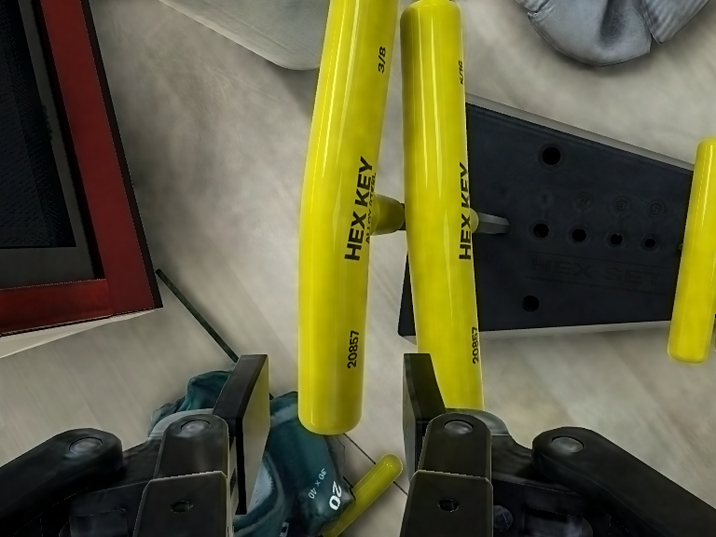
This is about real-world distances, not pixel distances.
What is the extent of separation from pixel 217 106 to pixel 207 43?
44 mm

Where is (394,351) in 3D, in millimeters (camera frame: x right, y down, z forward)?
(23, 52, 382)

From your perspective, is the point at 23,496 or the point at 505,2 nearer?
the point at 23,496

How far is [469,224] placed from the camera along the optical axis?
175mm

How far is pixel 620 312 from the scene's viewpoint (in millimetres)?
307

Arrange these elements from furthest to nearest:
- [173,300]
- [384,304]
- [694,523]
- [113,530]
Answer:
[173,300] > [384,304] > [113,530] > [694,523]

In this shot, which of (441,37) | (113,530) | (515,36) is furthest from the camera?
(515,36)

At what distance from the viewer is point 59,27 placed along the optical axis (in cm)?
38.2

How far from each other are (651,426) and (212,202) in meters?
0.306

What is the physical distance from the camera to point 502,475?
0.108 meters

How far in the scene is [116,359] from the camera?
46.1 centimetres

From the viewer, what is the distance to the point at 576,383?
34.4cm

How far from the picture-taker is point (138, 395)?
455 mm

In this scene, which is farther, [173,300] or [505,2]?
[173,300]

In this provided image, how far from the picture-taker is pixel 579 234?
1.107 feet

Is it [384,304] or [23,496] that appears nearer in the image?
[23,496]

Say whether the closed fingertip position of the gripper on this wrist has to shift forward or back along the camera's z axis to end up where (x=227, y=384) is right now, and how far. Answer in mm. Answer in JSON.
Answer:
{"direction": "back", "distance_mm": 25}

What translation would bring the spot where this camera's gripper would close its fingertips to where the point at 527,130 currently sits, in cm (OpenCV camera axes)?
(9.1, -10.1, 14.9)

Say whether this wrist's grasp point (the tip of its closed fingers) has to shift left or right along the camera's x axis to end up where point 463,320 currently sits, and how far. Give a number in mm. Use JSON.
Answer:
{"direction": "right", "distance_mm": 36}

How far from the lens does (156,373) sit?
44.8 centimetres

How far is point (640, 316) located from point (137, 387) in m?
0.346

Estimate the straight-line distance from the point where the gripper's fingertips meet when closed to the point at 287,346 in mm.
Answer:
252

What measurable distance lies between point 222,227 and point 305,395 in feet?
0.884

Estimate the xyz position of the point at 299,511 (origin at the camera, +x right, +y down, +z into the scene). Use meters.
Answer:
(-0.036, 0.150, 0.377)

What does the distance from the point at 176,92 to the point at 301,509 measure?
29.2 centimetres

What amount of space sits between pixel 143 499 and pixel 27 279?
0.277 m

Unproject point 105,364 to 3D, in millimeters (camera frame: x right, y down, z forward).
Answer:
(-192, 73, 465)
